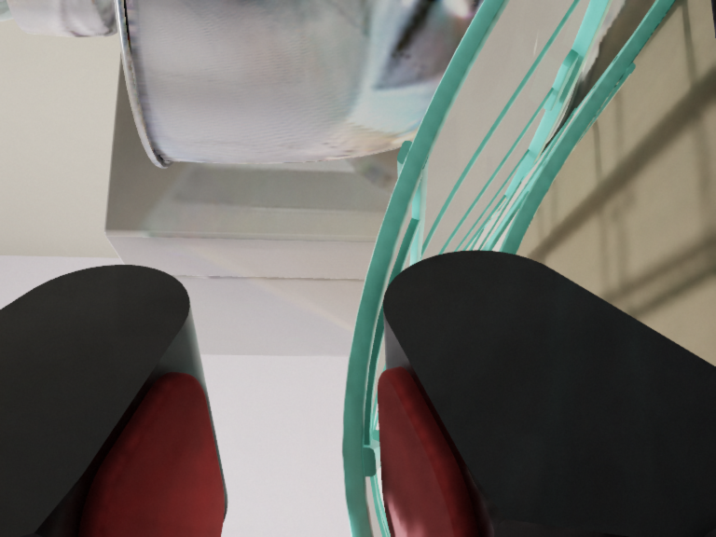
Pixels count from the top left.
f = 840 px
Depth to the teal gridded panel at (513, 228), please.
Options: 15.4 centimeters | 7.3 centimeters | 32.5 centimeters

15.4 centimeters

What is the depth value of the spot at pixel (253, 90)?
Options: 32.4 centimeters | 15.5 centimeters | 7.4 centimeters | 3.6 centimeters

32.4 centimeters

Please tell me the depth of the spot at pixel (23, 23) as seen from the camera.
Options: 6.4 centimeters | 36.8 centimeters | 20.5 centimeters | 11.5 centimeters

36.8 centimeters

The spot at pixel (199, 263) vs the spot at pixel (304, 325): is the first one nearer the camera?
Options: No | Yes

Yes

